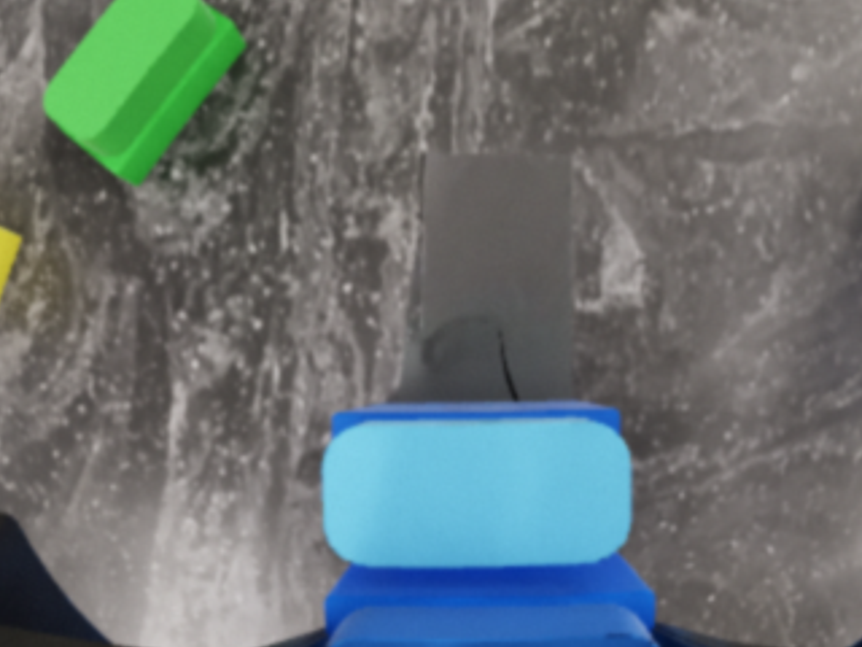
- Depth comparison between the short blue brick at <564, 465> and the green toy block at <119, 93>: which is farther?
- The green toy block
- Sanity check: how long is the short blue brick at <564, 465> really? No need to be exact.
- 2 inches
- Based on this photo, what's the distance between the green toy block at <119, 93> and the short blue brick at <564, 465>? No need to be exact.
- 7 inches
